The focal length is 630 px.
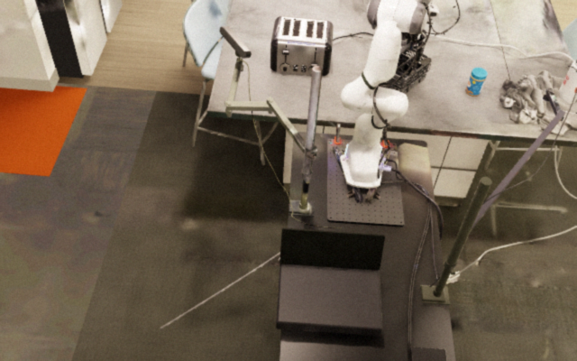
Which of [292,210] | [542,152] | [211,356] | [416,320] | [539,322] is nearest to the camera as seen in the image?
[416,320]

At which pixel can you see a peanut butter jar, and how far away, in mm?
[473,87], 2973 mm

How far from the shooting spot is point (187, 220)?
3.648 meters

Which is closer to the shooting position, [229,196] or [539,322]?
[539,322]

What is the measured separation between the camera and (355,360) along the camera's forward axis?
2089 millimetres

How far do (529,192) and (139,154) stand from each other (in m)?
2.468

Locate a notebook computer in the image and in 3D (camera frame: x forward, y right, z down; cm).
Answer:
(324, 271), at (223.9, 12.7, 32.4)

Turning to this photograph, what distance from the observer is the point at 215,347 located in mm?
3139

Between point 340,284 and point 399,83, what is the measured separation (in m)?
1.155

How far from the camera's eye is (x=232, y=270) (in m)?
3.440

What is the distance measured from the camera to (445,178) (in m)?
3.619

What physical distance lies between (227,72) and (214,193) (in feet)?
3.173

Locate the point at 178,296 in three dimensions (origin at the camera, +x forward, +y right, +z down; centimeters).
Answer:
(331.7, -58.5, 61.4)

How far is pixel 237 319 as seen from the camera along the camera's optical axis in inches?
127.68

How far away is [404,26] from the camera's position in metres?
2.226

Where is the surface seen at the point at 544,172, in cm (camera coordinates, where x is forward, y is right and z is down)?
(403.1, 164.6, -4.9)

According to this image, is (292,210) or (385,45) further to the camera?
(292,210)

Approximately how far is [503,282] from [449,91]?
116.0cm

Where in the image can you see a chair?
(201,41)

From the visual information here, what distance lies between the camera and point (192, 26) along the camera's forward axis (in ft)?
11.492
